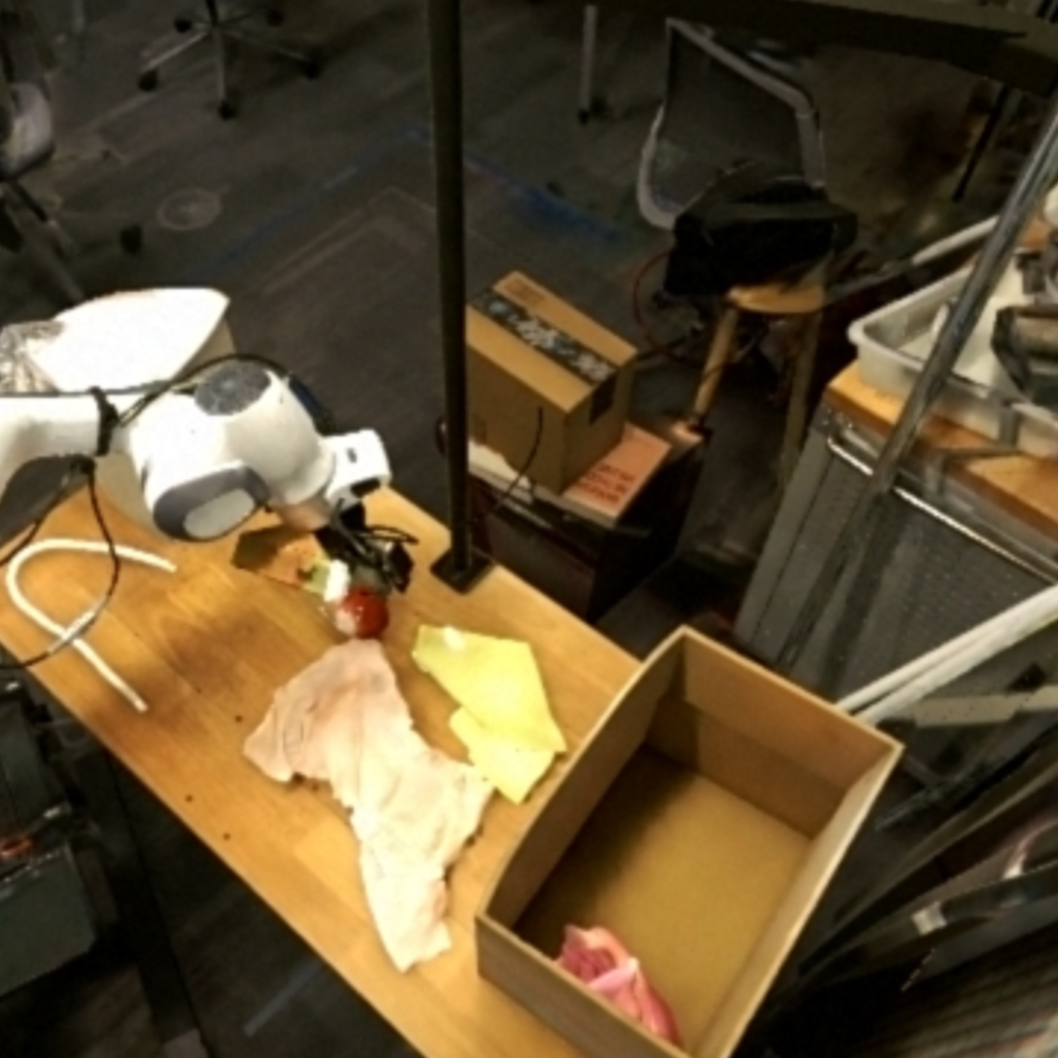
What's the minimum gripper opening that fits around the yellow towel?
Roughly 0.5 ft.
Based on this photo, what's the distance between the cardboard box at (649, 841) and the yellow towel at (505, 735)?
Roughly 0.8 ft.
